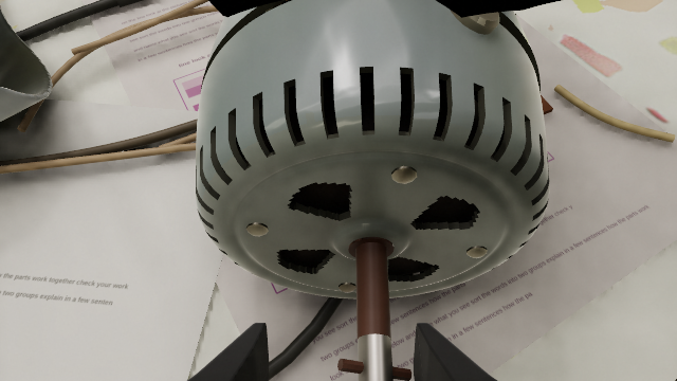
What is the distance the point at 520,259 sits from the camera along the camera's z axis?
0.19 metres

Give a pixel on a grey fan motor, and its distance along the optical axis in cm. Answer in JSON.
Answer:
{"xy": [453, 176], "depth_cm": 11.4}

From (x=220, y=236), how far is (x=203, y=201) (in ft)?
0.04

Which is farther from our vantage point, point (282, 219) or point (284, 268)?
point (284, 268)

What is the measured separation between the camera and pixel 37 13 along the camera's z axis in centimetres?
27.7

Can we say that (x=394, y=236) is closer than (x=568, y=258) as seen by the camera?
Yes

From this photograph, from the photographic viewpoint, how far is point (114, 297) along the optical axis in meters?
0.18

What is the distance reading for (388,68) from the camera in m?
0.11

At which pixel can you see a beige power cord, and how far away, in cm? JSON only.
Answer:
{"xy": [122, 36], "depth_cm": 24.2}

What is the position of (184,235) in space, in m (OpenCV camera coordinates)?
(-0.059, 0.017, 0.197)

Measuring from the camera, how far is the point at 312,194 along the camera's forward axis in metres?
0.13

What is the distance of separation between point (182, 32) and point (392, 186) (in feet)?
0.62

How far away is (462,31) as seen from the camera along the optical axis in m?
0.12

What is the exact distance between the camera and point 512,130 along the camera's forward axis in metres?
0.11

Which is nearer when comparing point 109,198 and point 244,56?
point 244,56

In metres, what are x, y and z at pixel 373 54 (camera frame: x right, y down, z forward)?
(0.007, -0.028, 0.108)

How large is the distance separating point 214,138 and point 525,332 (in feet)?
0.40

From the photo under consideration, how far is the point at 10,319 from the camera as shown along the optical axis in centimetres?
18.0

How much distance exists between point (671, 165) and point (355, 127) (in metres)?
0.17
